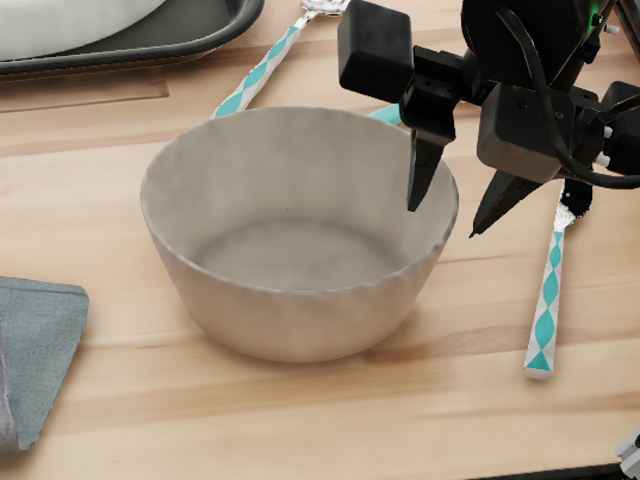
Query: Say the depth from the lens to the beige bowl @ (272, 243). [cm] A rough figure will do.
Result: Roughly 200 centimeters
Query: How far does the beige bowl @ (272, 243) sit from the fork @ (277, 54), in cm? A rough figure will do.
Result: Roughly 18 centimeters
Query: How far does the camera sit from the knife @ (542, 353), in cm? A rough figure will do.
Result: Roughly 192 centimeters
